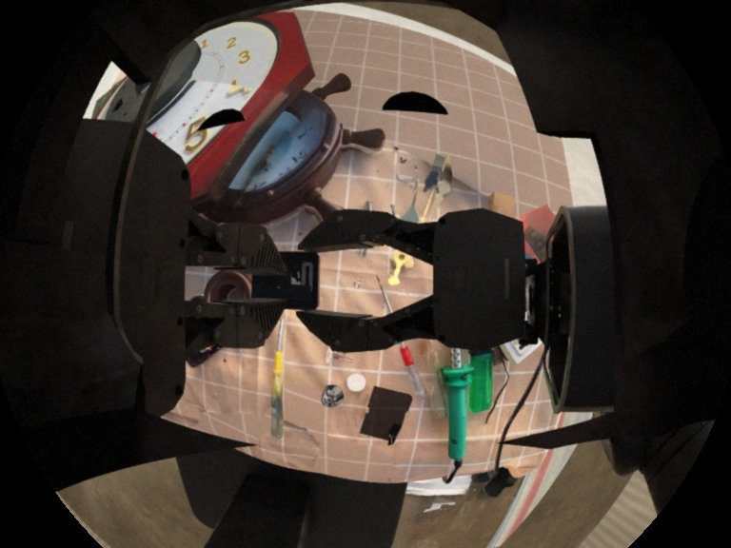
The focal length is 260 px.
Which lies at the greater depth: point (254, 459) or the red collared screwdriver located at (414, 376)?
point (254, 459)

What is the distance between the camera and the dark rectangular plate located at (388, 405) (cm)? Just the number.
24.8

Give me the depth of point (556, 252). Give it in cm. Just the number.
7.4

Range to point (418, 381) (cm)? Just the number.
24.1

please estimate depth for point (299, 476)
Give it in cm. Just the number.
42.8

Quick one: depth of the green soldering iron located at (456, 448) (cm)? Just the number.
22.6

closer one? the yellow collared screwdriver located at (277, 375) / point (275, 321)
point (275, 321)

